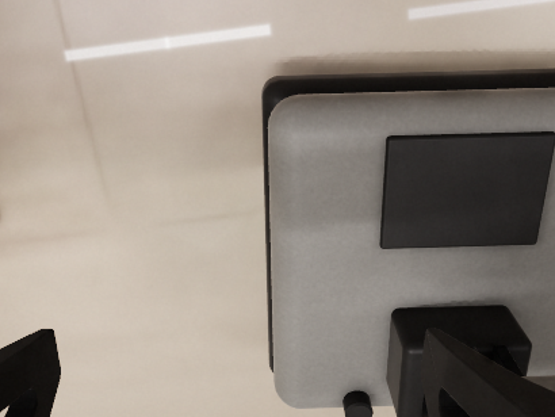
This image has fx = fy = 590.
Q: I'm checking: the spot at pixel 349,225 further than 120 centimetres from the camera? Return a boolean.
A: false
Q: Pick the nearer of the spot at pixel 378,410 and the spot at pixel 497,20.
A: the spot at pixel 497,20
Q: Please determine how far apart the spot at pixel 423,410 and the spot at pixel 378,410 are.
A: 39.8 centimetres
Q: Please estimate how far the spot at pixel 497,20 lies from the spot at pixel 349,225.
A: 37.1 centimetres
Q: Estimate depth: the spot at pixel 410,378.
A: 73.5 centimetres
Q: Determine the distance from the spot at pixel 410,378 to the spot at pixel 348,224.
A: 20.6 centimetres
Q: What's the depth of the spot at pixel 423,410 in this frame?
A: 75.3 centimetres
